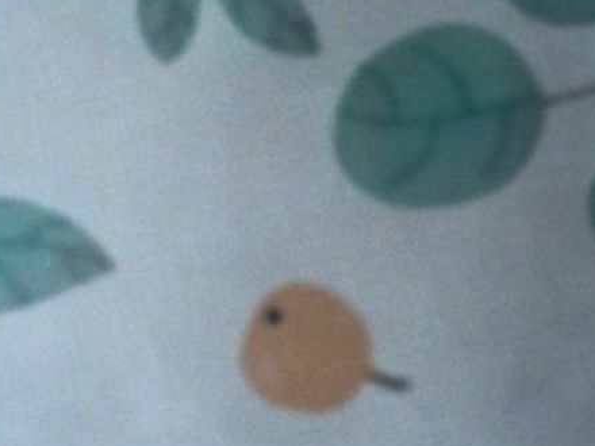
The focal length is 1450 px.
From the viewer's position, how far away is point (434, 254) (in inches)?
9.48

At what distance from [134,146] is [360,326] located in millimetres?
50

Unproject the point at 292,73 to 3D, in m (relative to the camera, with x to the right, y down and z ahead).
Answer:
(-0.001, -0.026, 0.249)

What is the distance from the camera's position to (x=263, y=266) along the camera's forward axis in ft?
0.800

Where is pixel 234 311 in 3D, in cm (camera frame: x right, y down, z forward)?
(-1.0, 1.5, 24.3)

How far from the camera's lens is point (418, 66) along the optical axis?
247mm

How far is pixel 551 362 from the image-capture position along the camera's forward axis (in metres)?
0.235

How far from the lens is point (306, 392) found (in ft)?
0.785

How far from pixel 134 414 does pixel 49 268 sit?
29mm

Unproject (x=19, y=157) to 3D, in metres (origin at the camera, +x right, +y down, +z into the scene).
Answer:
(-0.048, -0.011, 0.252)

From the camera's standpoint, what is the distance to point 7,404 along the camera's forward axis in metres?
0.245

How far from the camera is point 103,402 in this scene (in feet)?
0.798

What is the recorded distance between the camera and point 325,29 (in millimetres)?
250

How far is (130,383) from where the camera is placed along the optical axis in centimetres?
24.3
